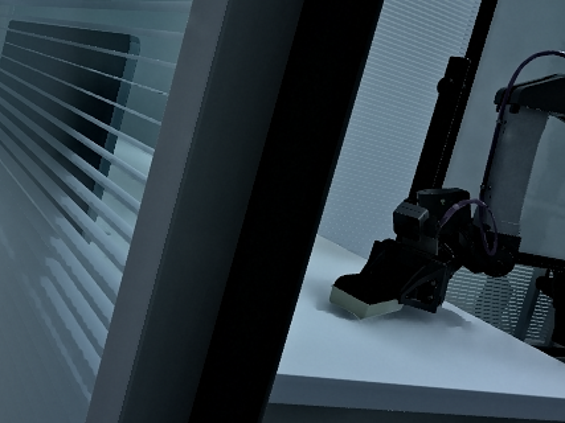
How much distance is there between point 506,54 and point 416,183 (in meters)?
0.29

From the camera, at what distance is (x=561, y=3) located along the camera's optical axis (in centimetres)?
142.0

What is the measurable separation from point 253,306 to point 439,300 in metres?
0.61

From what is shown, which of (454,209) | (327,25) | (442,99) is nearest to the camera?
(327,25)

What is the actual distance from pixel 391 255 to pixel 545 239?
2.120 ft

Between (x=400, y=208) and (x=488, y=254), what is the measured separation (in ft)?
0.49

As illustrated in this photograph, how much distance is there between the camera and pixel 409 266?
1.02 meters

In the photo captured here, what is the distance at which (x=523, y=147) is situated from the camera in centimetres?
106.8

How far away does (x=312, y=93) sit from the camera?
0.43 metres

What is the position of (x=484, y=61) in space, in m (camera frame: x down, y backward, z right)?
(-0.268, -1.356, 0.361)

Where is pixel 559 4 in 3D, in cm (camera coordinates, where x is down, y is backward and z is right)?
(-38.5, -141.8, 51.4)

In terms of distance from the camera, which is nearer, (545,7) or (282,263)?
(282,263)

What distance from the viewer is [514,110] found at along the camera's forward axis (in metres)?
1.05

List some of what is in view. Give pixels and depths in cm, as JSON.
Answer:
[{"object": "whiteboard eraser", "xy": [372, 299], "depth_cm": 89.3}]

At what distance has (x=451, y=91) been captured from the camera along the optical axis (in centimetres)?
131.8

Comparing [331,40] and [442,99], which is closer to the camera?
[331,40]

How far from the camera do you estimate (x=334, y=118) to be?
44.3cm

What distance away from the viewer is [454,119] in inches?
52.99
